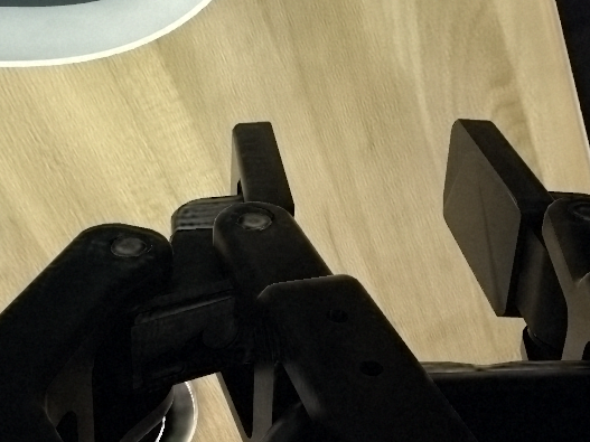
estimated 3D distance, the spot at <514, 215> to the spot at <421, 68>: 0.226 m
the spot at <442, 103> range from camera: 0.372 m
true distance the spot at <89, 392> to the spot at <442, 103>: 0.287 m
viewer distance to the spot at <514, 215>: 0.144 m
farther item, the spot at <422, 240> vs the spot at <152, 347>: the spot at <422, 240>
